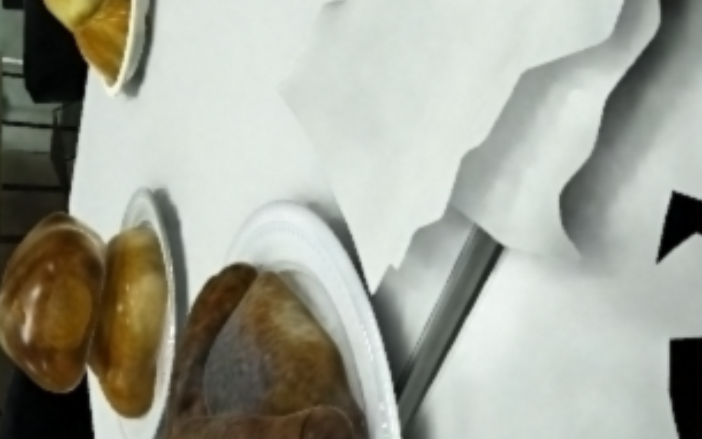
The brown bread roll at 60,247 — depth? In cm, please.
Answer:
Approx. 43 cm
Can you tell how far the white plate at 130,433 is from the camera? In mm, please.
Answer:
Approx. 494 mm
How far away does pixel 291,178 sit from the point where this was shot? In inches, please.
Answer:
Approx. 11 in
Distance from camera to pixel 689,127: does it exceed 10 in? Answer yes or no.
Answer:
No
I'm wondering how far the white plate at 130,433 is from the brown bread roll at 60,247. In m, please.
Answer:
Approx. 0.15 m
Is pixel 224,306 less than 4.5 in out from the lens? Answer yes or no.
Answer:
No
